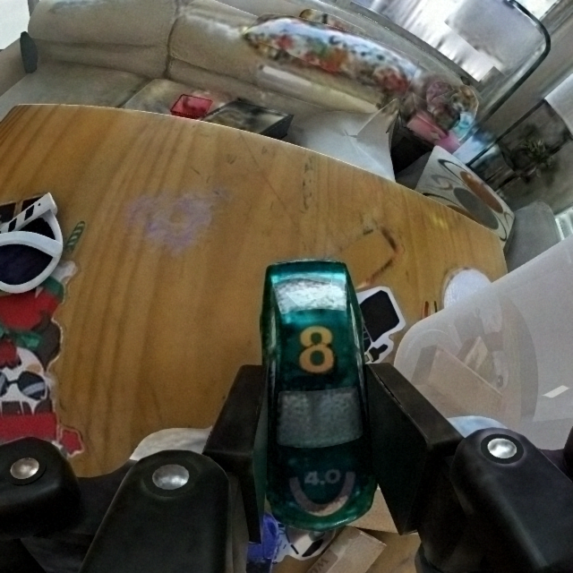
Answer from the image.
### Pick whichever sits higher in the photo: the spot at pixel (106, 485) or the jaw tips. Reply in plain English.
The jaw tips are higher in the photo.

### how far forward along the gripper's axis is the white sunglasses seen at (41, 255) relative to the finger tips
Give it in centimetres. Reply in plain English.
Something like 5.1 cm.

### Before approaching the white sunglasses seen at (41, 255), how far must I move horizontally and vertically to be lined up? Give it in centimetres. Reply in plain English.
13.9 cm left and 4.2 cm up to line up with the white sunglasses seen at (41, 255).

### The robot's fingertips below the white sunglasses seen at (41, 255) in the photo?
Yes.

